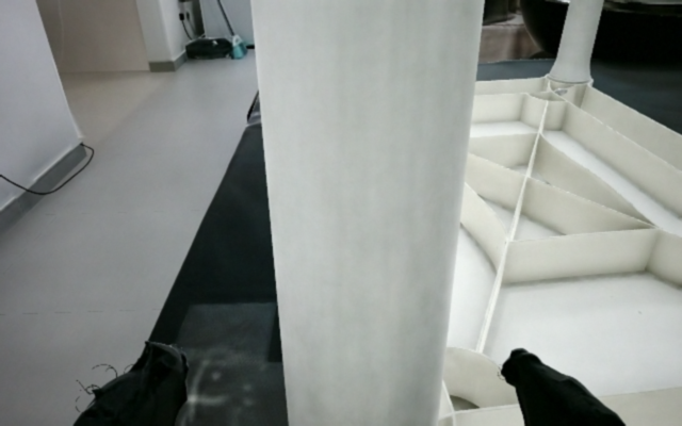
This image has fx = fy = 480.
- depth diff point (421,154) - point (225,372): -22 cm
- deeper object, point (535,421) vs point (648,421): Point (648,421)
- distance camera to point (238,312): 33 cm
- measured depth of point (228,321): 32 cm
